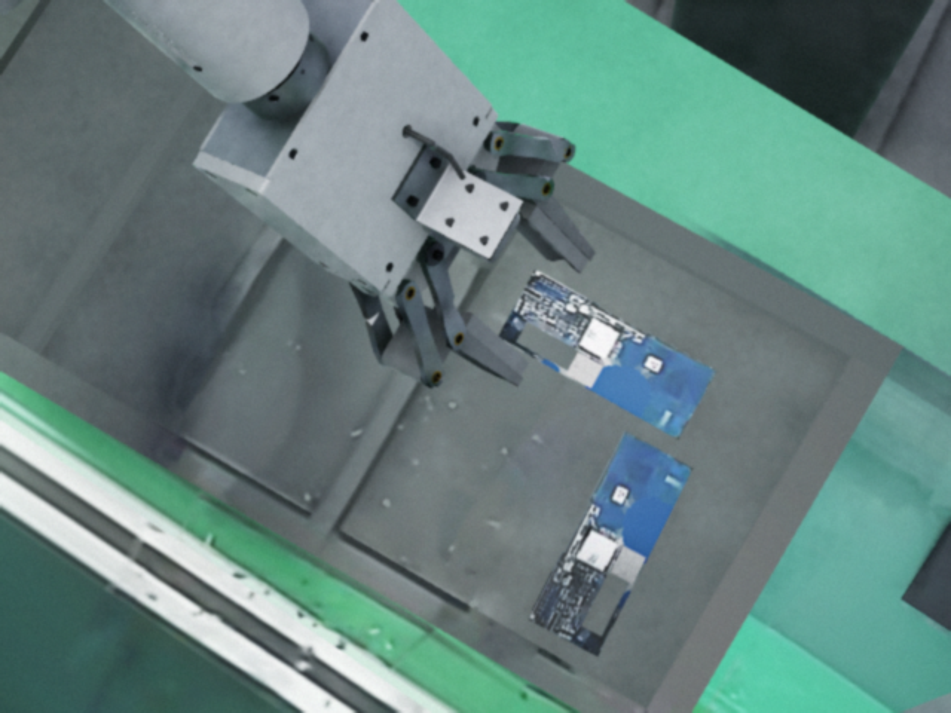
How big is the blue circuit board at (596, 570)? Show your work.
Actual size ≈ 9.8 cm
Opposite edges: (562, 638), (659, 448)
Size in pixels = √((659 - 562)² + (638 - 448)²) = 213 px
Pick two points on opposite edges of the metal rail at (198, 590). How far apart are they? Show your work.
Actual size ≈ 3.8 cm
Opposite edges: (169, 634), (215, 565)
Size in pixels = √((215 - 169)² + (634 - 565)²) = 83 px
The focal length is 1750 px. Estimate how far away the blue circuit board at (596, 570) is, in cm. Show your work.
Depth = focal length × actual size / size in pixels = 1750 × 9.8 / 213 = 80.5 cm
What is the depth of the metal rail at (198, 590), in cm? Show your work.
Depth = focal length × actual size / size in pixels = 1750 × 3.8 / 83 = 80.1 cm
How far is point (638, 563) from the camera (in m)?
0.808
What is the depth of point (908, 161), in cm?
118.9
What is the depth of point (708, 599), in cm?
80.7
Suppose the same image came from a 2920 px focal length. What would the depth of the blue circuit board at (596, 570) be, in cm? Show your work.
Depth = focal length × actual size / size in pixels = 2920 × 9.8 / 213 = 134.3 cm
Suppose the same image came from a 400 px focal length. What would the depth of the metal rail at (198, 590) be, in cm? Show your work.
Depth = focal length × actual size / size in pixels = 400 × 3.8 / 83 = 18.3 cm
